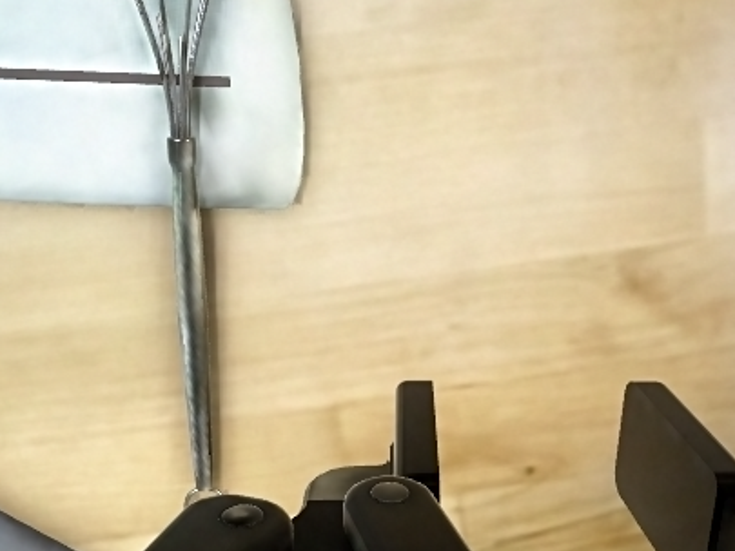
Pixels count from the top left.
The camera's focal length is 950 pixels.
the small whisk at 193,319 to the point at 158,546 dist:
0.15 m
the small whisk at 193,319 z distance from camera:
0.25 m
nearest to cam (the point at 325,401|the point at 423,508):
the point at 423,508
the point at 291,542 depth from viewpoint:
0.11 m
estimated depth of the point at 62,463:
0.27 m
Euclidean distance the point at 581,461 to the point at 291,542:
0.18 m
more remote of the point at 158,546 and the point at 186,468:
the point at 186,468
